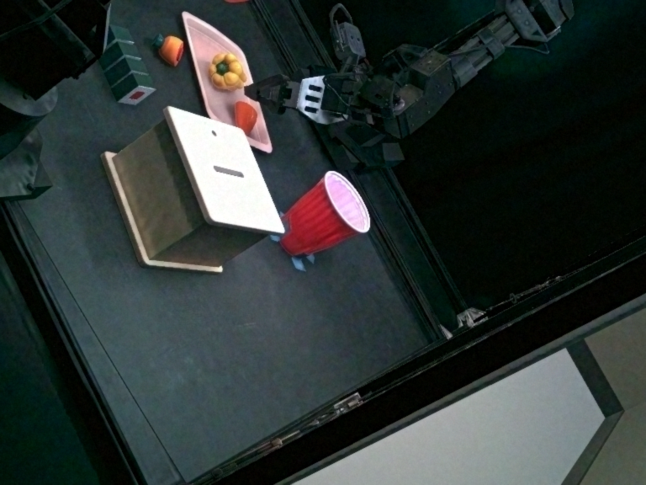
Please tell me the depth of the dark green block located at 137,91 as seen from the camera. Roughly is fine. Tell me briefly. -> 1.3 m, roughly.
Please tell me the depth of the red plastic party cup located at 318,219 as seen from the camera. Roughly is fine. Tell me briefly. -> 1.4 m, roughly.
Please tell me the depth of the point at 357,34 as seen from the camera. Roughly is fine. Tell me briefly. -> 1.5 m, roughly.
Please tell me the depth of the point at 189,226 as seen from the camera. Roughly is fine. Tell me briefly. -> 1.1 m, roughly.
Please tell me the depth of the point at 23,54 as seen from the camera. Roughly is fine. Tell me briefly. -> 0.9 m, roughly.
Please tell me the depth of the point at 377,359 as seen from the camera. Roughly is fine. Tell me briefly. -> 1.5 m, roughly.
